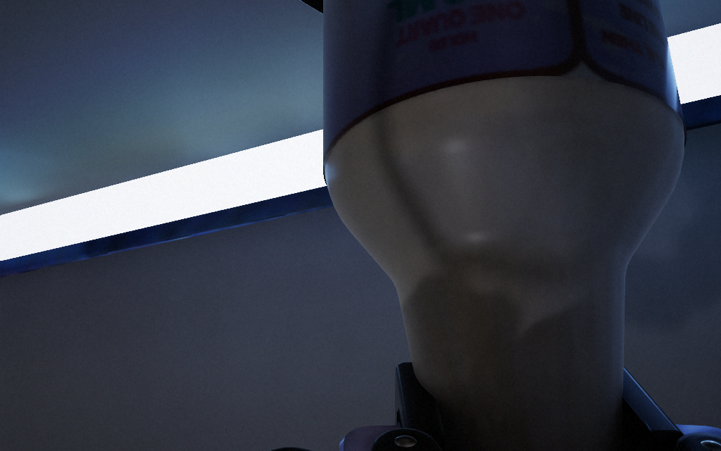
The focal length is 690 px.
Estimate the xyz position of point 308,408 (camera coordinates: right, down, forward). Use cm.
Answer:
(-3.4, 11.9, 45.2)

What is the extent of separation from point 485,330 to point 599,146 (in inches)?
1.65

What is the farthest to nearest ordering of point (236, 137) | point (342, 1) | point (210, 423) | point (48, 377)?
point (48, 377) → point (236, 137) → point (210, 423) → point (342, 1)

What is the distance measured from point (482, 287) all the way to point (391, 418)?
0.994 feet

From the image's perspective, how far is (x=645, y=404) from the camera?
13.9cm

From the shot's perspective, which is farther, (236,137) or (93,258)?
(93,258)

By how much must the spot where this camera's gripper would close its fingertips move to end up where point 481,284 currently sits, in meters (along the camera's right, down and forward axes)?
(-0.011, -0.029, -0.029)

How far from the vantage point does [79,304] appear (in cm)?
58.9

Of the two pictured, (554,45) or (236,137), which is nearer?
(554,45)

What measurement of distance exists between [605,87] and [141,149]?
18.15 inches

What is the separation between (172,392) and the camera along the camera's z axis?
51.0cm

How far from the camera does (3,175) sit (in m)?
0.581

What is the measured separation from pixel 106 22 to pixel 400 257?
1.024ft

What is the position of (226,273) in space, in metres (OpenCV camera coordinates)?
(-0.101, 0.036, 0.523)

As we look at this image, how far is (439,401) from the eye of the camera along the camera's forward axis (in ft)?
0.467

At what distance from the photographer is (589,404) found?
134 millimetres

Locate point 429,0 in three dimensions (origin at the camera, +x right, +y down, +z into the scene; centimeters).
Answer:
(1.4, -4.6, 14.3)

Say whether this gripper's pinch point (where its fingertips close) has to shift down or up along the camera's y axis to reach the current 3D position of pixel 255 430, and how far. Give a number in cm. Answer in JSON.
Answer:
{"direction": "down", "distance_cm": 9.7}

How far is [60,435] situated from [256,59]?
343mm

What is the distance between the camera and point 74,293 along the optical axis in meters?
0.597

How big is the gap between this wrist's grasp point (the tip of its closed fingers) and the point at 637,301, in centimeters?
23.9

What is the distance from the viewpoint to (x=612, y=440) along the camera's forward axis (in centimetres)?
13.6

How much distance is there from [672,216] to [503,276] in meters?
0.285

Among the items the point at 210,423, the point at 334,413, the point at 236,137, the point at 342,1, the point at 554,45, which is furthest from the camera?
the point at 236,137

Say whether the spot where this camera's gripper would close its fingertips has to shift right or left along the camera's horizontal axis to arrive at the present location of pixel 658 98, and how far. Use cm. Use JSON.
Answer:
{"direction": "right", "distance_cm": 2.5}

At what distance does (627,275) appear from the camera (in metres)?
0.384

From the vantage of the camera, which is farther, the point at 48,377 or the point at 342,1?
the point at 48,377
